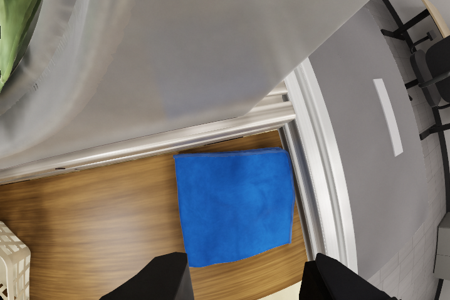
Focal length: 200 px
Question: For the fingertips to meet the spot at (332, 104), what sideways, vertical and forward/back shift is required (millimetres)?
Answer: right: 191 mm, up: 87 mm, forward: 334 mm

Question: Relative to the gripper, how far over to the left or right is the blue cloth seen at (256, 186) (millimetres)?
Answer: right: 12 mm

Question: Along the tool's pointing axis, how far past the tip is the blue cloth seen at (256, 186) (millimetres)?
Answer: 111 mm

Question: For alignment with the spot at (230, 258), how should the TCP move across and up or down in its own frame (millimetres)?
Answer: left: 10 mm, down: 63 mm

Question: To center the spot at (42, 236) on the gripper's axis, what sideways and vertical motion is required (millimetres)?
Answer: left: 205 mm, down: 61 mm

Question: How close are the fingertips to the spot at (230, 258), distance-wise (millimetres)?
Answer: 104 mm

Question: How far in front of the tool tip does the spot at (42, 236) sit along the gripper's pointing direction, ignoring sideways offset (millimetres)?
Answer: 46 mm

